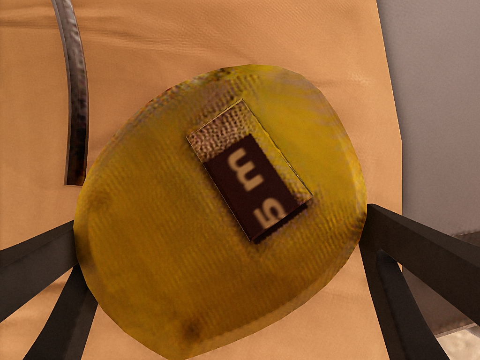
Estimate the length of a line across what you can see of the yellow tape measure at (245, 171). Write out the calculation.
Actual span: about 8.2 cm
Edges: (63, 183), (359, 164)
Span in the image = sqrt((359 - 63)^2 + (183 - 164)^2) = 297 px
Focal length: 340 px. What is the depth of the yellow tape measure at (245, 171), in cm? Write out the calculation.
Depth = focal length * actual span / span in the image = 340 * 8.2 / 297 = 9.4 cm
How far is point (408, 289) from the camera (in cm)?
9.0
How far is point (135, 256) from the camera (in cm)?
8.4
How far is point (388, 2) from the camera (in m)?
0.18
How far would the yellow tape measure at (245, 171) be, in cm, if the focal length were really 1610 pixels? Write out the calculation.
Depth = focal length * actual span / span in the image = 1610 * 8.2 / 297 = 44.5 cm
